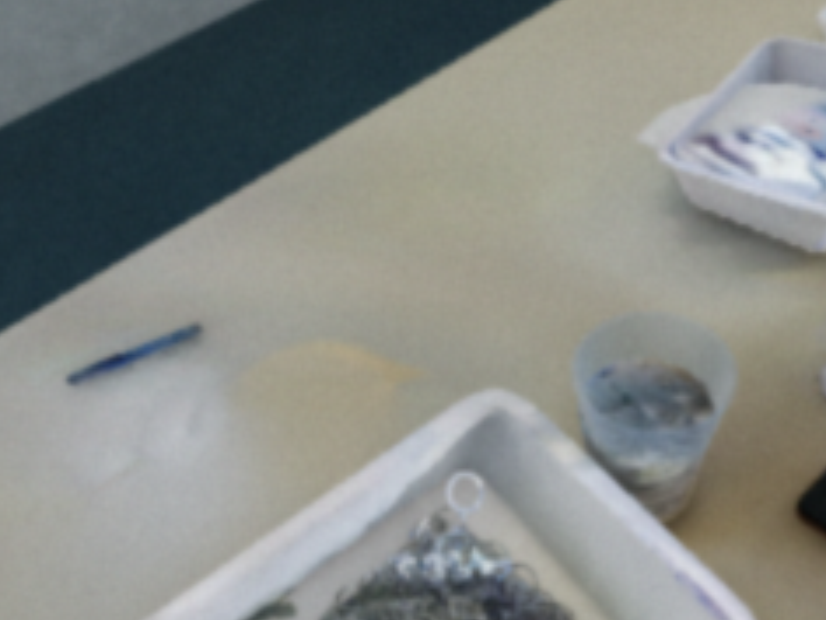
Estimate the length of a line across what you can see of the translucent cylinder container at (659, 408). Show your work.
Real size ≈ 9.2 cm
Edges: (570, 374), (713, 437)
Apparent size = √((713 − 570)² + (437 − 374)²) = 156 px
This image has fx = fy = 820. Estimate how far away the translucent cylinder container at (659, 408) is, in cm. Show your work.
Depth = focal length × real size / apparent size = 820 × 9.2 / 156 = 48.4 cm
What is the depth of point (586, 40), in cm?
104.2
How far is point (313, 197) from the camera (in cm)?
89.8
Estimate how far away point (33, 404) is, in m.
0.74
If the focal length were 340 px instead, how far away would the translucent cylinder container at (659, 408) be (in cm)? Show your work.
Depth = focal length × real size / apparent size = 340 × 9.2 / 156 = 20.1 cm
